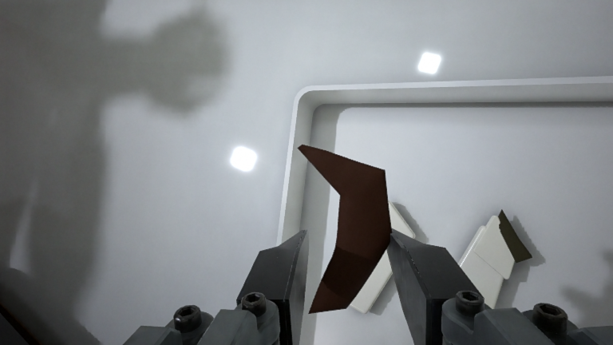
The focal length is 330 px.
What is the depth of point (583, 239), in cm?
24.3
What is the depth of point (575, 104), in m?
0.254
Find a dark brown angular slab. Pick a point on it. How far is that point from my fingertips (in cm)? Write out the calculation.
Where the fingertips would meet: pixel (346, 235), depth ~ 13.6 cm
Dark brown angular slab: pixel (366, 210), depth ~ 11.7 cm
Forward = object depth - fingertip depth = 11.7 - 13.6 = -1.9 cm
Right of the fingertips ~ 0.5 cm
Down from the fingertips ~ -1.2 cm
Total distance = sqrt(forward**2 + right**2 + down**2) = sqrt((-1.9)**2 + 0.5**2 + (-1.2)**2) = 2.3 cm
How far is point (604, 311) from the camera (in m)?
0.234
